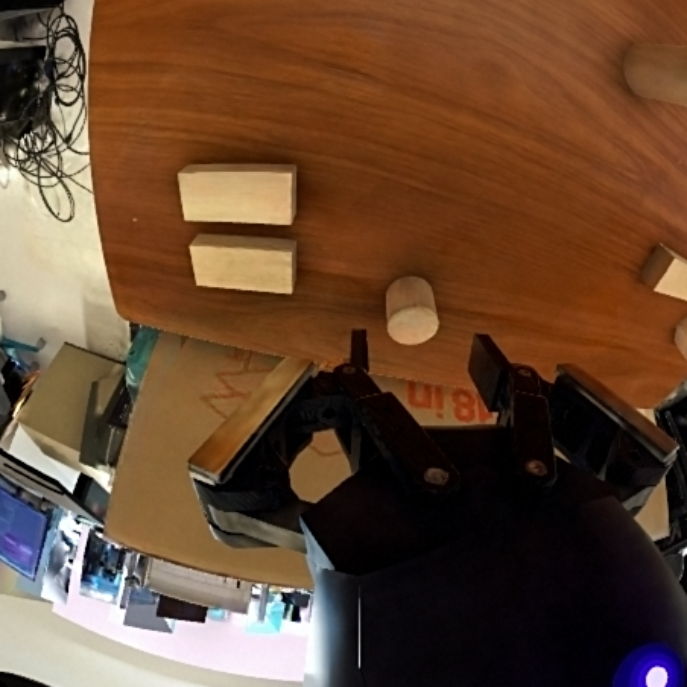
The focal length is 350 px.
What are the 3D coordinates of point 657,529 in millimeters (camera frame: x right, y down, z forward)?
(382, 243, 264)

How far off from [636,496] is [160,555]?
0.869ft

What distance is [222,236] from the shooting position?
18.6 cm

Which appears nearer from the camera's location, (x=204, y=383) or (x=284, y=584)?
(x=284, y=584)

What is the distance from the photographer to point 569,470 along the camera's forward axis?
0.255ft

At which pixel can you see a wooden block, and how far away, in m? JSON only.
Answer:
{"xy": [266, 186], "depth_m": 0.152}

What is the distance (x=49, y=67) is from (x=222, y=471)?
1.26 meters

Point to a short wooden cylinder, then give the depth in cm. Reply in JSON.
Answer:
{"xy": [415, 303], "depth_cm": 18.4}

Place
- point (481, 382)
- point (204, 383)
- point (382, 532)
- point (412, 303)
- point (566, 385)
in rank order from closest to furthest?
point (382, 532)
point (566, 385)
point (481, 382)
point (412, 303)
point (204, 383)

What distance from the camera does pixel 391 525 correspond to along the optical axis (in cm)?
6.6

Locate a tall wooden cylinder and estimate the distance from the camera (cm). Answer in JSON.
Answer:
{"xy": [652, 63], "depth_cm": 7.6}

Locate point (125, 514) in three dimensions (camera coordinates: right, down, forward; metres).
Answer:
(-0.156, 0.126, 0.197)

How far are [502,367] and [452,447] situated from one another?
56mm

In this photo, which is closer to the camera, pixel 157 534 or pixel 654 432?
pixel 654 432

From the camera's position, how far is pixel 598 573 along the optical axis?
0.03m

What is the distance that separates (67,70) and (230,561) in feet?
4.04

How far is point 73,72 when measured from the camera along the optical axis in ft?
1.90

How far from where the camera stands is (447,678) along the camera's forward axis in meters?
0.03

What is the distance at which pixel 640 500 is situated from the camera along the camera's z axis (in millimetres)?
73

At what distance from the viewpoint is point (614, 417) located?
88 millimetres
